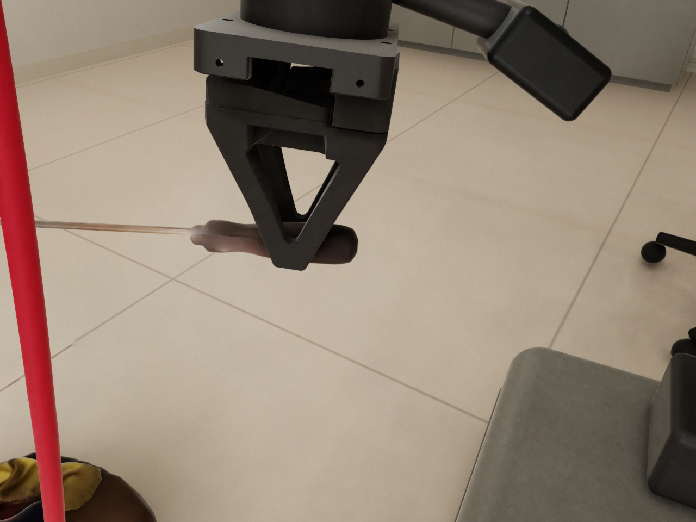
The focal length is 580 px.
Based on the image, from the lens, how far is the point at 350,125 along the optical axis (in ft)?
0.664

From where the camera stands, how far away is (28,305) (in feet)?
0.208

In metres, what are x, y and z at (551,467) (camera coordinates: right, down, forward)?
(0.204, 0.206, 0.582)

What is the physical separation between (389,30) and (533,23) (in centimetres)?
6.6

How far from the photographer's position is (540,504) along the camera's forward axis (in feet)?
1.795

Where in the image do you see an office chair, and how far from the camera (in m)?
[650,255], 1.232 m

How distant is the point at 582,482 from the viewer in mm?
568

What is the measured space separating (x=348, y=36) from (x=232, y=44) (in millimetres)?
43

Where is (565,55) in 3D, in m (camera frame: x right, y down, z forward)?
(0.076, -0.071, 0.202)

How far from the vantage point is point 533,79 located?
0.207 m

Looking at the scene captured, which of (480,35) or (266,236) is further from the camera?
(266,236)

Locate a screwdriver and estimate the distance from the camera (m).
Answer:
(213, 238), 0.263 m

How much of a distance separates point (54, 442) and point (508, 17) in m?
0.197

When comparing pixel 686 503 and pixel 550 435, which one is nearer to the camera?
pixel 686 503

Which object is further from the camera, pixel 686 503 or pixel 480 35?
pixel 686 503

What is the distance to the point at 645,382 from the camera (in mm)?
685

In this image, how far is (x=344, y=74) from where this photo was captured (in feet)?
0.599

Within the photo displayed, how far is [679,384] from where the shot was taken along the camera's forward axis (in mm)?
566
